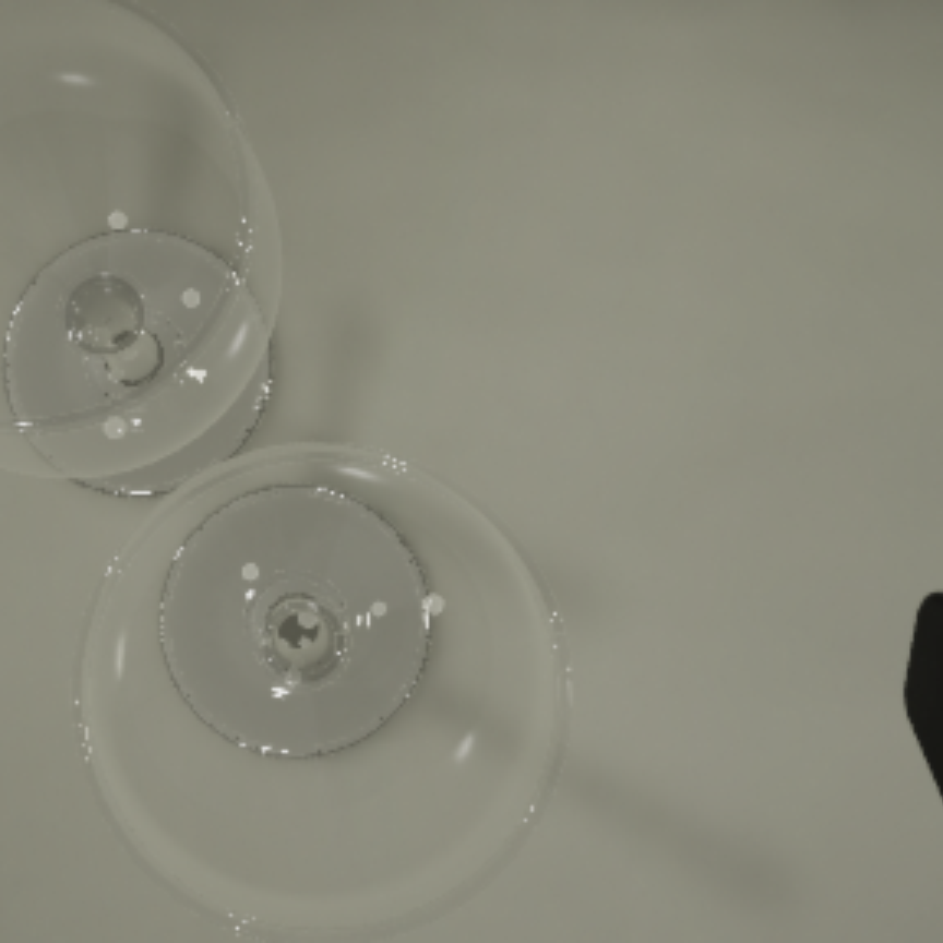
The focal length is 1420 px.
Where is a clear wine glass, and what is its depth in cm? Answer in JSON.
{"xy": [306, 643], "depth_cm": 22.6}
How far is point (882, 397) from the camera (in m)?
0.293
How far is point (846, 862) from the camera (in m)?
0.288
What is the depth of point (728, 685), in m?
0.290
